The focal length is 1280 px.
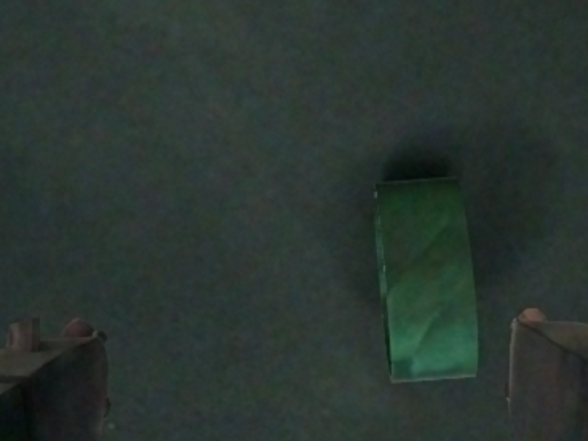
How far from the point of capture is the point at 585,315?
320mm

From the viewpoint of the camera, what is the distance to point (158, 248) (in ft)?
1.032

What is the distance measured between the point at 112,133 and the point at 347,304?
2.89 inches

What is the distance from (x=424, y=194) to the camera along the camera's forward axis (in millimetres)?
282

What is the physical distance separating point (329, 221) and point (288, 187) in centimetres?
1.4

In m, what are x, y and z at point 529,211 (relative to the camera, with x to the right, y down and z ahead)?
(0.056, -0.002, 0.302)

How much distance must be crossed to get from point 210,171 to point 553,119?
80 millimetres

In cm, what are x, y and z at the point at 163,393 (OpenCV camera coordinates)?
(-3.4, 4.6, 34.3)

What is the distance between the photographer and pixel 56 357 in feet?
0.474

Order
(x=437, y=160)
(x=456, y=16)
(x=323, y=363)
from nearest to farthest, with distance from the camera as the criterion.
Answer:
(x=456, y=16)
(x=437, y=160)
(x=323, y=363)

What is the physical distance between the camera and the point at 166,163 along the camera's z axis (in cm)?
30.0

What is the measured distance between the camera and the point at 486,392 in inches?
13.24

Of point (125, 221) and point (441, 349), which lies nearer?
point (441, 349)

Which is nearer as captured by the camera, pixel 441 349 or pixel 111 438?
pixel 441 349

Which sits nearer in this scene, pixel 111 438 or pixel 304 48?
pixel 304 48

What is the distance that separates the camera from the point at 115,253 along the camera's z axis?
0.316 metres

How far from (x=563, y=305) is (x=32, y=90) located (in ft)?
0.455

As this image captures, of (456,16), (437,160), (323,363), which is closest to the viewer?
(456,16)

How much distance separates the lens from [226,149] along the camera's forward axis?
11.69 inches

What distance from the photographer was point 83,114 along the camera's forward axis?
293 millimetres

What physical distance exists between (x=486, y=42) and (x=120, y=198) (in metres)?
0.094

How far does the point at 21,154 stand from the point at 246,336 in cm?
7.4

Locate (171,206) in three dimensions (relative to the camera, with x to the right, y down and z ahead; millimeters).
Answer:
(-29, -3, 307)
